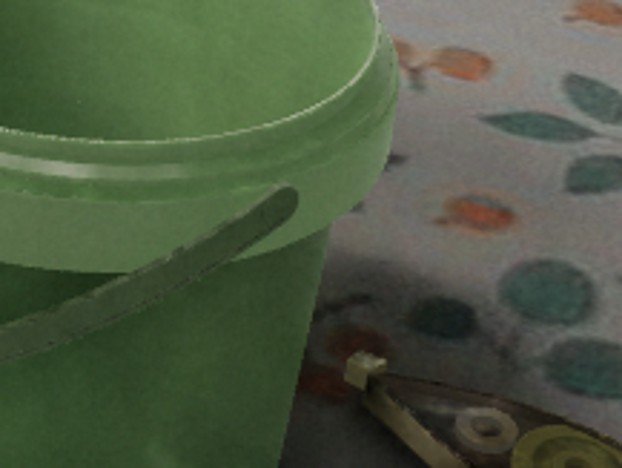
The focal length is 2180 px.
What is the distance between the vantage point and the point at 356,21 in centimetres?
51.8

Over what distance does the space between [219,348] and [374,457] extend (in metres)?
0.09

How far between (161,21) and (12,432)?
13.2 cm

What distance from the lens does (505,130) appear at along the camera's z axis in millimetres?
720

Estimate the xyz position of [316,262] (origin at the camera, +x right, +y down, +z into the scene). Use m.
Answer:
(0.001, 0.007, 0.507)

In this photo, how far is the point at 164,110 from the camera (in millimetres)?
579

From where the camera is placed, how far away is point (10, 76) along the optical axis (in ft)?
1.88

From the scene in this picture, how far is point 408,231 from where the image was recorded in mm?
659

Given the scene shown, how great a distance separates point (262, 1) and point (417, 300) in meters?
0.12

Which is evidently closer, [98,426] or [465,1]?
[98,426]

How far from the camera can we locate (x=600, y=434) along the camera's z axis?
56.8cm

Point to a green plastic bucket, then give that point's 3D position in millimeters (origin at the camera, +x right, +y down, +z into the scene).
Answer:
(133, 268), at (-36, 7, 449)

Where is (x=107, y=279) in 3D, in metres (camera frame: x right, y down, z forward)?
(-0.043, 0.010, 0.461)

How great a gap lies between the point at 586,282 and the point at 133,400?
0.677 ft

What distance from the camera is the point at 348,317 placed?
0.62m

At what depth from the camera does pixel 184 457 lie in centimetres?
50.1
